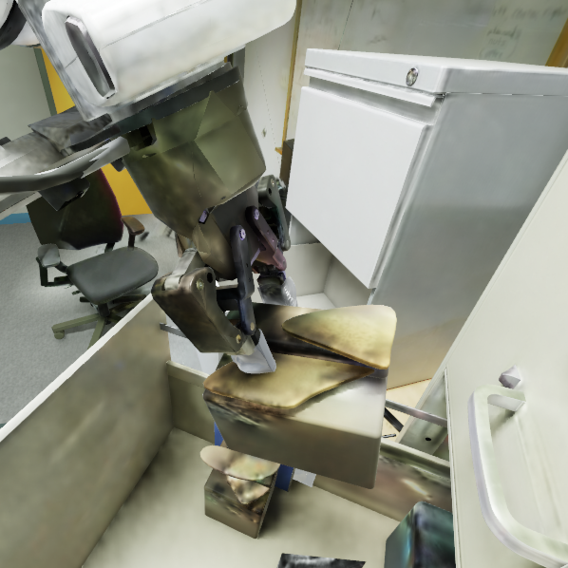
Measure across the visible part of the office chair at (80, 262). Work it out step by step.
Physical size ≈ 57.2 cm
Edge pixels: (40, 277), (133, 244)
Size in pixels = √((133 − 40)² + (277 − 244)²) = 99 px
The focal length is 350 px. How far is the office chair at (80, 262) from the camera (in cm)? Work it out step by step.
Depth = focal length × physical size ÷ size in pixels = 350 × 57.2 ÷ 99 = 202.2 cm
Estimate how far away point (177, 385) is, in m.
0.547
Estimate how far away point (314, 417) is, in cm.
23.2
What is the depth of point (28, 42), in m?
0.222
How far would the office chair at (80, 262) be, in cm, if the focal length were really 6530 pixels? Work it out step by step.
Depth = focal length × physical size ÷ size in pixels = 6530 × 57.2 ÷ 99 = 3772.9 cm
